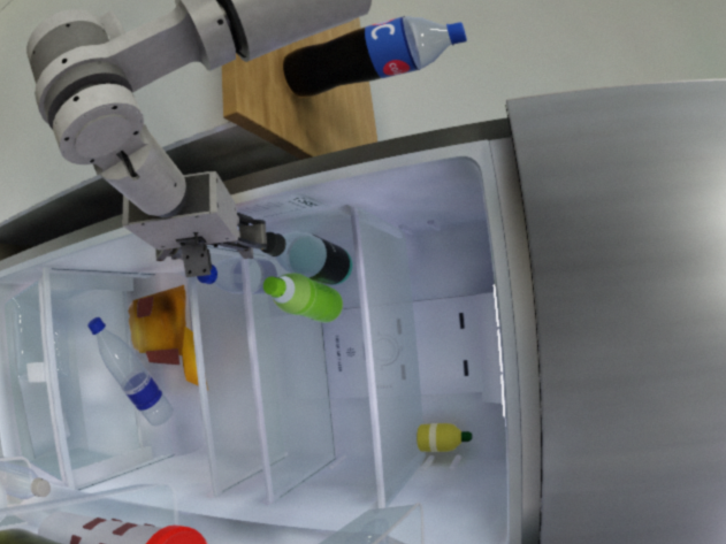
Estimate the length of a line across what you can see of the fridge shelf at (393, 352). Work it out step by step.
Actual span ≈ 46.2 cm
Opposite edges: (380, 218), (407, 482)
Span in pixels = sqrt((407 - 380)^2 + (482 - 218)^2) = 265 px
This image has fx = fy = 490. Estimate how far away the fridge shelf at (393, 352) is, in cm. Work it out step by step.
Depth = focal length * actual span / span in pixels = 490 * 46.2 / 265 = 85.4 cm
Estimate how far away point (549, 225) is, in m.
0.427
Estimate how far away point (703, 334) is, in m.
0.363
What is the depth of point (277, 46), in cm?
29.6
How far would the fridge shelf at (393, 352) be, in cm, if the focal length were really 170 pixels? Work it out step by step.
Depth = focal length * actual span / span in pixels = 170 * 46.2 / 265 = 29.6 cm
